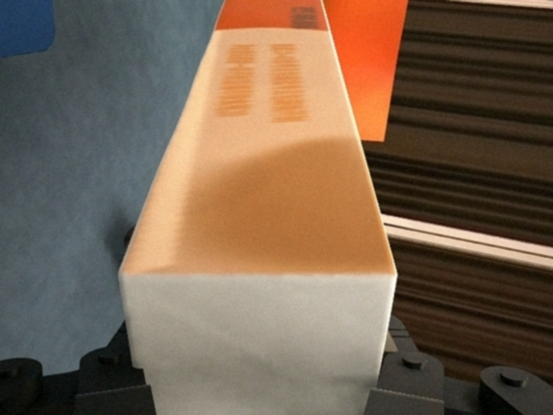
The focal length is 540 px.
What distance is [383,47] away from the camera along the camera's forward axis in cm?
30.5

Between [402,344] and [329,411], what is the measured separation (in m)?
0.03

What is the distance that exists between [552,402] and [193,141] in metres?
0.10

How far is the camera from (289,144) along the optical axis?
0.14 m

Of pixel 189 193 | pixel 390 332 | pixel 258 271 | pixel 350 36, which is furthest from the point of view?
pixel 350 36

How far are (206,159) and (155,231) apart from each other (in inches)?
1.16

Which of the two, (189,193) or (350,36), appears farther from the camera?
(350,36)

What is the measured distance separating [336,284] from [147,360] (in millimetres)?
41

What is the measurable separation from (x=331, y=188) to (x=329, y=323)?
1.24 inches

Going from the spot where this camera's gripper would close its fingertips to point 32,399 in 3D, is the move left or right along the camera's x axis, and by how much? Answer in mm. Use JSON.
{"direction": "left", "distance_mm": 43}

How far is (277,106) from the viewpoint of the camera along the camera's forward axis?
6.16 inches

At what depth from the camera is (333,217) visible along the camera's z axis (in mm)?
108

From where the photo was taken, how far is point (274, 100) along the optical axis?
0.16m

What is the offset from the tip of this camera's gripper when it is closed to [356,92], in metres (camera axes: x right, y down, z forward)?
(0.049, -0.102, 0.159)

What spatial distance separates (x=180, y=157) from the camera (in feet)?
0.42

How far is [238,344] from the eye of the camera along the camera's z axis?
0.10m

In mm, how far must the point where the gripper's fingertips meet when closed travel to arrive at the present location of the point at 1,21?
151

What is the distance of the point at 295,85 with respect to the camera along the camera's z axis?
17.1 centimetres

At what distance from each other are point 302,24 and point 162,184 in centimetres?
14.1

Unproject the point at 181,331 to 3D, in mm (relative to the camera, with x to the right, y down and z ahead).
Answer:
(-18, 23, 101)

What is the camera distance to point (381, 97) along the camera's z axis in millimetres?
318

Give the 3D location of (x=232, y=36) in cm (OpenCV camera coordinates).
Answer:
(-1.7, -6.8, 21.6)

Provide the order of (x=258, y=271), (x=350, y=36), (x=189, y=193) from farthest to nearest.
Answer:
(x=350, y=36)
(x=189, y=193)
(x=258, y=271)

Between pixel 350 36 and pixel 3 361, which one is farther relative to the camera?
pixel 350 36

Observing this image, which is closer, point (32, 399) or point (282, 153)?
point (32, 399)

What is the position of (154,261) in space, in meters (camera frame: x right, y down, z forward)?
(-0.022, 0.010, 0.097)

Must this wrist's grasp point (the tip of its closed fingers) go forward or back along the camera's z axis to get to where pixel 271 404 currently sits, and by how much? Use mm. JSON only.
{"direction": "back", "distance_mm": 40}
